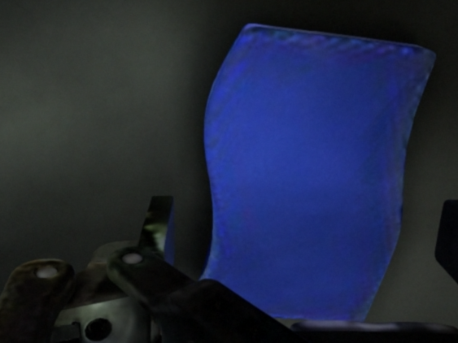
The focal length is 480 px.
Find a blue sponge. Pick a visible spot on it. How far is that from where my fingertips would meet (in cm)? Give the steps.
Where the fingertips would meet: at (296, 208), depth ≈ 16.7 cm
Blue sponge: at (311, 132), depth ≈ 16.6 cm
Ahead = object depth − fingertip depth = 16.6 − 16.7 = -0.1 cm
Right of the fingertips ≈ 0.5 cm
Down from the fingertips ≈ -2.6 cm
Distance = √(ahead² + right² + down²) = √((-0.1)² + 0.5² + (-2.6)²) = 2.6 cm
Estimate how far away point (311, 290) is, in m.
0.19
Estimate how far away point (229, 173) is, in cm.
17.0
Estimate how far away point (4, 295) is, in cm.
9.7
